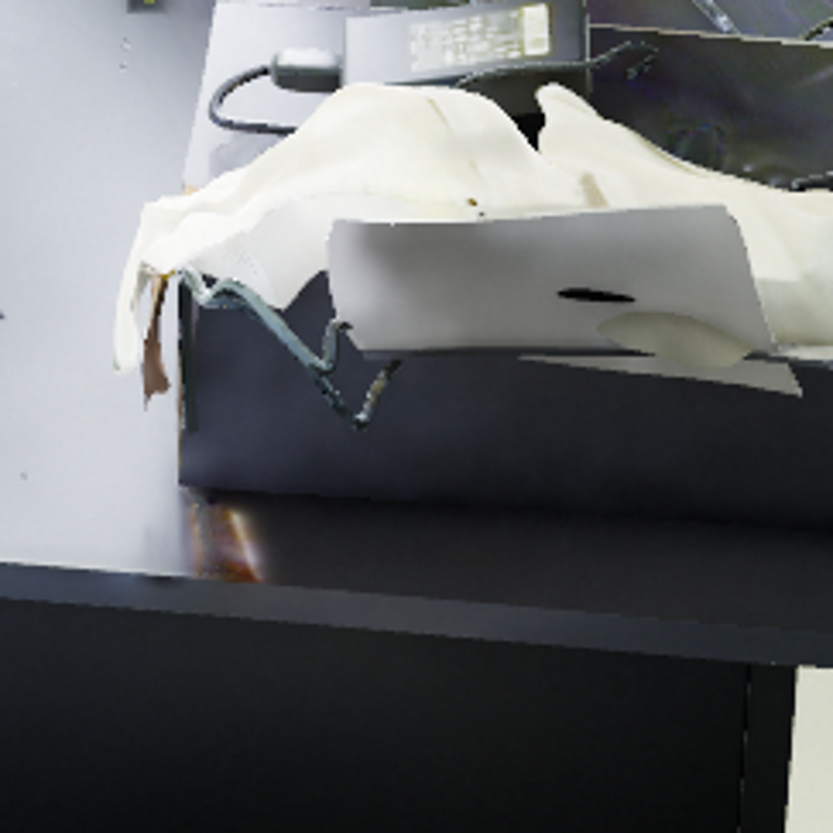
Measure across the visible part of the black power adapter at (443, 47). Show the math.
Actual size ≈ 17.0 cm
Edges: (271, 68), (589, 31)
Apparent size = sqrt((589 - 271)^2 + (68 - 31)^2) = 320 px
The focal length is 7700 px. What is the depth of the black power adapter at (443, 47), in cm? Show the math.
Depth = focal length * actual size / apparent size = 7700 * 17.0 / 320 = 409.1 cm
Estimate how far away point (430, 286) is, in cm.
384.3
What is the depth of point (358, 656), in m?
4.100
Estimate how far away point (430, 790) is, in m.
4.148
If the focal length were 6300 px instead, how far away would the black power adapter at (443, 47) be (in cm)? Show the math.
Depth = focal length * actual size / apparent size = 6300 * 17.0 / 320 = 334.7 cm
